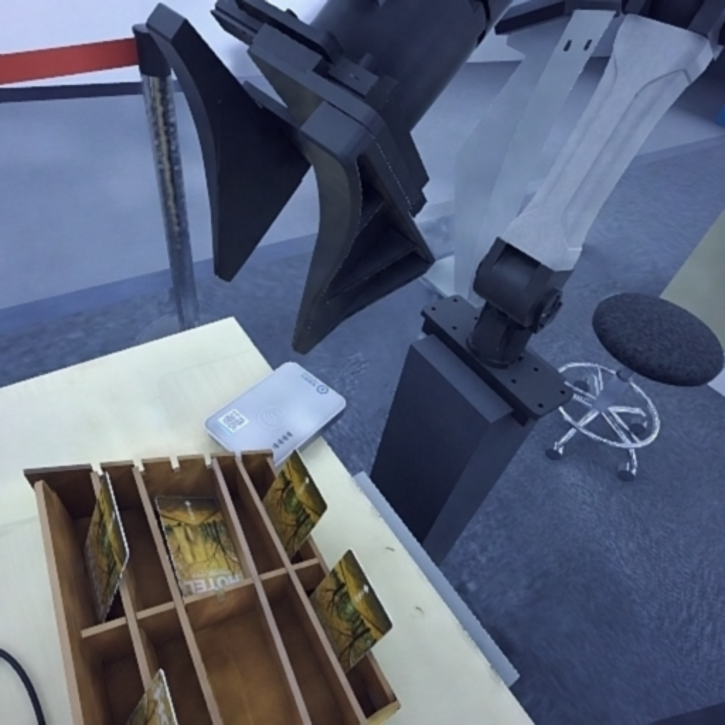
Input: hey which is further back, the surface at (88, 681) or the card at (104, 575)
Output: The card at (104, 575).
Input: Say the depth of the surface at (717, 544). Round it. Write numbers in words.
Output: Fifty-two inches.
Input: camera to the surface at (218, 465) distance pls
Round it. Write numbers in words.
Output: Fourteen inches.
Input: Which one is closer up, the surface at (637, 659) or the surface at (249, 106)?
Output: The surface at (249, 106).
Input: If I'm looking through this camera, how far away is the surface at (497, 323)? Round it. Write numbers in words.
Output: Twenty-one inches.
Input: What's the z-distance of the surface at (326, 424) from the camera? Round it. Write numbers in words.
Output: Nineteen inches.
